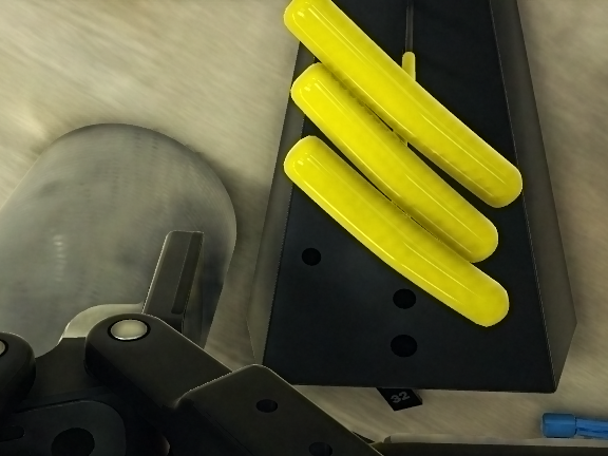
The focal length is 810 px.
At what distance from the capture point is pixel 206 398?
0.091 meters

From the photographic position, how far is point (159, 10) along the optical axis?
0.318 meters

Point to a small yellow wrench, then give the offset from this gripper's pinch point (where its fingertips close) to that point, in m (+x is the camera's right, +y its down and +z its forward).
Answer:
(453, 284), offset (0.018, 0.010, 0.053)

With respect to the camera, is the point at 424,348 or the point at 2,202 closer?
the point at 424,348

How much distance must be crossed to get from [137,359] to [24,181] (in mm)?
243

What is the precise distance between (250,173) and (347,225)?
0.479 feet

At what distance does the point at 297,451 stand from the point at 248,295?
12.36 inches

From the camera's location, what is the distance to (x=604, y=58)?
1.021 ft

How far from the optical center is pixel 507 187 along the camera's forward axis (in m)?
0.224

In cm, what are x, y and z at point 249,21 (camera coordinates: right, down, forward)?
(-2.1, -8.1, 31.7)

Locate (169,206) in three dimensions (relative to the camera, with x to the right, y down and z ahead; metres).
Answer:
(-0.053, -0.008, 0.316)

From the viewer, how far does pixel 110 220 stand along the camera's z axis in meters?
0.292

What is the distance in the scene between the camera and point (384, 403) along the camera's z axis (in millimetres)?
428

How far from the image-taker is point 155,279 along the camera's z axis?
133 millimetres

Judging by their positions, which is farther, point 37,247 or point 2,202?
point 2,202

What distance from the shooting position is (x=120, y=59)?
0.332 m

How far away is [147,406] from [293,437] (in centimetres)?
2.3
